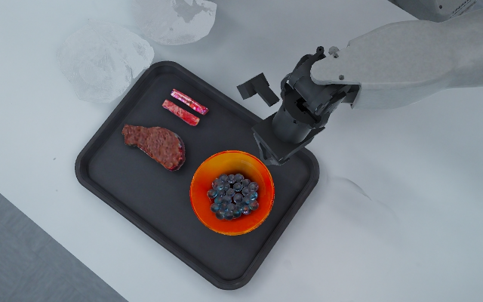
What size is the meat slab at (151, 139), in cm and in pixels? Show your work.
Physical span ~ 14.5 cm
Edges: (125, 124), (185, 159)
Span in the image = sqrt((185 - 125)**2 + (159 - 124)**2) = 69 px
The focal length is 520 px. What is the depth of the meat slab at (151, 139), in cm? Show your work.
Depth = focal length * physical span / span in the image = 520 * 14.5 / 69 = 109.3 cm
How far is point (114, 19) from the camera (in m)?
1.125
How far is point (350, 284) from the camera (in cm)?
96.3
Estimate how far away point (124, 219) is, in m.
1.024
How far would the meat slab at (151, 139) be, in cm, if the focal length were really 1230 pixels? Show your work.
Depth = focal length * physical span / span in the image = 1230 * 14.5 / 69 = 258.5 cm
